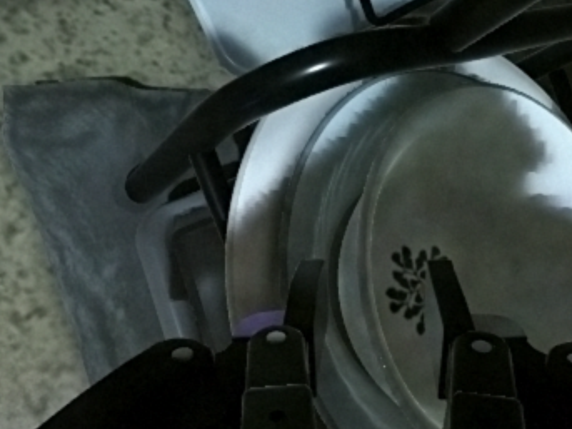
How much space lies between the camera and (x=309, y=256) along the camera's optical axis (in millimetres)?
199

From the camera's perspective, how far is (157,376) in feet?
0.370

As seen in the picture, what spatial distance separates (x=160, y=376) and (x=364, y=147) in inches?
5.80

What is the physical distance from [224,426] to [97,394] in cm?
2.7

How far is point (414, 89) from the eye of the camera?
0.773 feet

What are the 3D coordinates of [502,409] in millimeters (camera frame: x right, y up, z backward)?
(36, -32, -90)

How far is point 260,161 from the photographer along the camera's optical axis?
0.654 feet

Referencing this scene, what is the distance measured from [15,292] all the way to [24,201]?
39 mm

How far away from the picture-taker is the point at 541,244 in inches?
10.04

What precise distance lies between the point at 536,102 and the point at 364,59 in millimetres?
92

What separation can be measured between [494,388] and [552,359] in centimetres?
1.6

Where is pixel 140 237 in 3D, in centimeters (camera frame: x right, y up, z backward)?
(-5.5, -0.9, -23.1)

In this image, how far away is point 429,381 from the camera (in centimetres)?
23.7

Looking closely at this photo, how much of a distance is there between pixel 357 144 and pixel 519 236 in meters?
0.098

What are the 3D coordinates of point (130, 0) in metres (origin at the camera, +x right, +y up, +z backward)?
(-0.077, 0.108, -0.303)

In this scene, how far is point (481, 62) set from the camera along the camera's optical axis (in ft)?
0.859

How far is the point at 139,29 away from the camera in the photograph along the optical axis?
30.2cm

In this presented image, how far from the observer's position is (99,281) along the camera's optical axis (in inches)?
10.25
